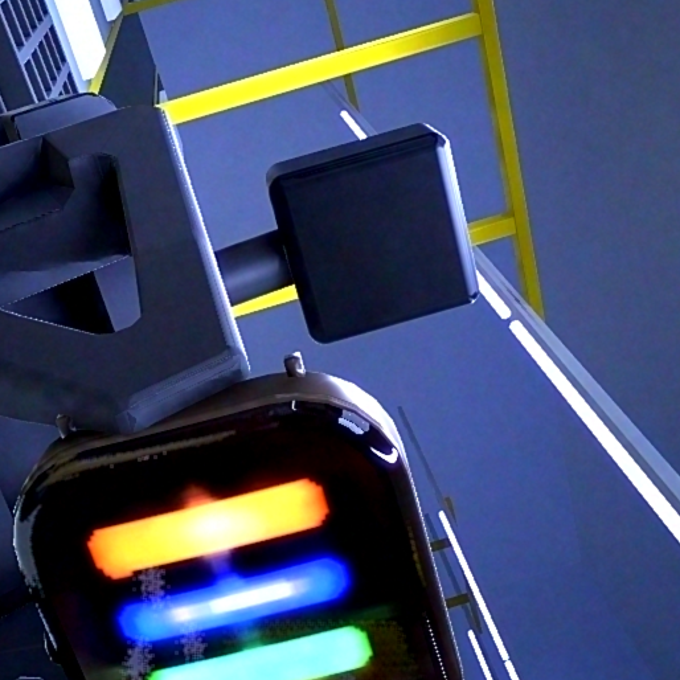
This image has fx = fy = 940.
(1) Find the depth of the watch near column 244, row 623.
1: 0.173 m
2: 0.096 m
Solution: 2
(2) The tray near column 16, row 11 is how far from the camera?
1: 2.053 m
2: 1.281 m
Solution: 2
(3) How far is the surface at column 465, row 238 from me, looking through this camera?
1: 0.107 m
2: 0.431 m
3: 0.053 m
4: 0.215 m
Solution: 4
